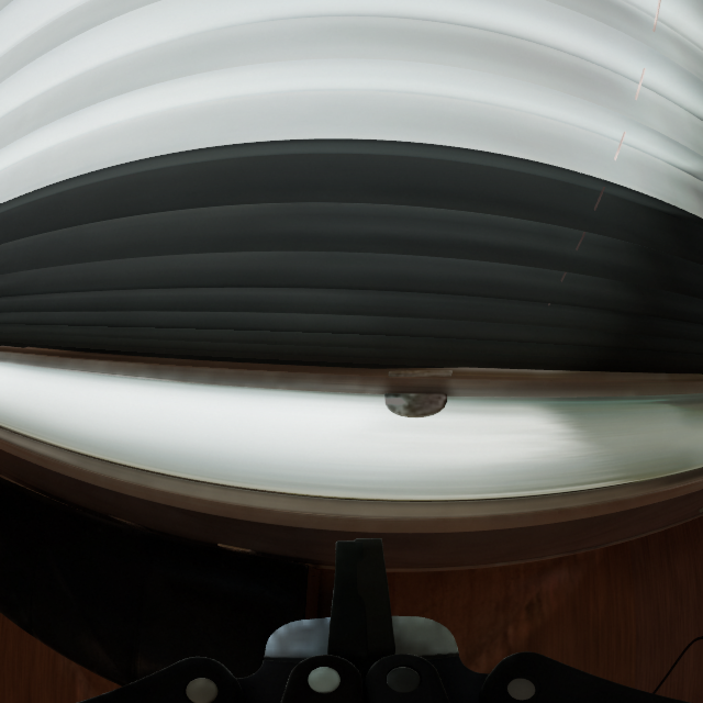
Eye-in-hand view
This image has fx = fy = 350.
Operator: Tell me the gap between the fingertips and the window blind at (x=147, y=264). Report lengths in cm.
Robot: Measured at the fingertips, my distance to the window blind is 14.6cm.
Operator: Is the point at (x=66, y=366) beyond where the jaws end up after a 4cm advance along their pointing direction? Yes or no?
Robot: Yes.
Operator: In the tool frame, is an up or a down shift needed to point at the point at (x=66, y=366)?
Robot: In gripper coordinates, the vertical direction toward the point at (x=66, y=366) is up.
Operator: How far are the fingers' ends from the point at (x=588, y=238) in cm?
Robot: From the end effector fingertips to the point at (x=588, y=238) it is 14.8cm.
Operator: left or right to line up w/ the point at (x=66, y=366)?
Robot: Relative to the end effector, the point at (x=66, y=366) falls on the left.
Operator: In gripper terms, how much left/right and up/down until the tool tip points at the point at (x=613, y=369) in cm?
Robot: The gripper is lined up with the point at (x=613, y=369) once it moves 15.1cm to the right and 3.7cm up.
